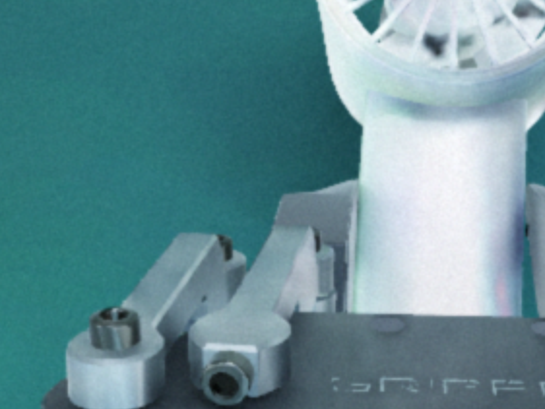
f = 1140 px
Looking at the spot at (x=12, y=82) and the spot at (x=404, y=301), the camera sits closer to the spot at (x=404, y=301).
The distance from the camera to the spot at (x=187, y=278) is 14.1 centimeters.
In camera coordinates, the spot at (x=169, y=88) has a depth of 30.5 centimeters.
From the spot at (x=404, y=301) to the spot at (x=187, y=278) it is 7.8 centimeters.
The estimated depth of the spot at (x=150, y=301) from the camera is 13.3 centimeters.
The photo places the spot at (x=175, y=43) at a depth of 31.0 centimeters.
